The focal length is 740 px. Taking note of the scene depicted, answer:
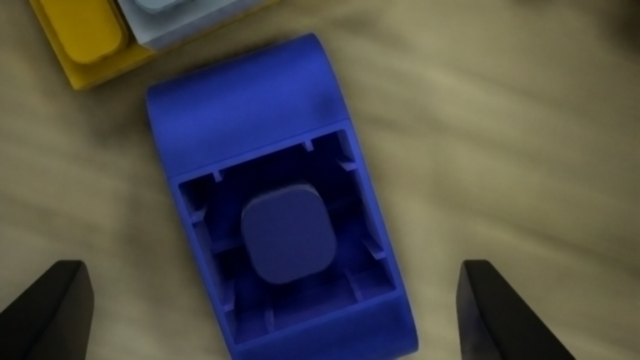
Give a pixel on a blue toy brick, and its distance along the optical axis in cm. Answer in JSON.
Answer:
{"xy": [267, 118], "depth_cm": 12.3}

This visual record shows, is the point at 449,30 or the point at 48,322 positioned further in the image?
the point at 449,30

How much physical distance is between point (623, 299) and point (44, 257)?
0.119 meters

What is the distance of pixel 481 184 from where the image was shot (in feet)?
0.493

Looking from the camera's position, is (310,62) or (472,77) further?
(472,77)

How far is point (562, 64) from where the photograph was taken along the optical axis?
0.149 metres

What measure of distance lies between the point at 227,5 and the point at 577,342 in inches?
3.98

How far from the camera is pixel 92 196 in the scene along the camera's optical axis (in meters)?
0.144

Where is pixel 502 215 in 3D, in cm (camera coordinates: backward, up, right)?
(-15.2, -0.7, 3.7)

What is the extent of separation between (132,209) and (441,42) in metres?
0.069

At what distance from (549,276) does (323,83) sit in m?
0.067

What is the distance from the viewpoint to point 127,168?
144mm

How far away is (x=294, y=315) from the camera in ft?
0.429

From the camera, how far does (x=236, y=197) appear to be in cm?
14.0

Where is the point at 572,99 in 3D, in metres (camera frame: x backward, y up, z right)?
(-0.150, 0.016, 0.051)

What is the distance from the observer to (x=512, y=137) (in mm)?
150

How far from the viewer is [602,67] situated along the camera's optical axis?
0.150 m
